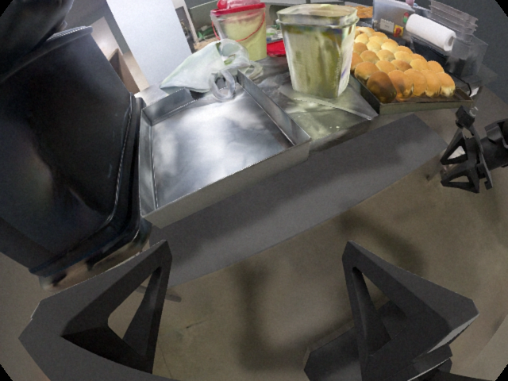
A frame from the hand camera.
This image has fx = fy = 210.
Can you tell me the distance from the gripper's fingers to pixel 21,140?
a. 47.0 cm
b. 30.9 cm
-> b.
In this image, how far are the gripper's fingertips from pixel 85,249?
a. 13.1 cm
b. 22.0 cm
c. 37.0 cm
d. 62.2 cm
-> c.
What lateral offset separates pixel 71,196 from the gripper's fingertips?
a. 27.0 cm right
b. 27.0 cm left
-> b.
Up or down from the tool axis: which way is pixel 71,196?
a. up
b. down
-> b.
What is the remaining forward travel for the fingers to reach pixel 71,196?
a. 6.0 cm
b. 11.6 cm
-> b.
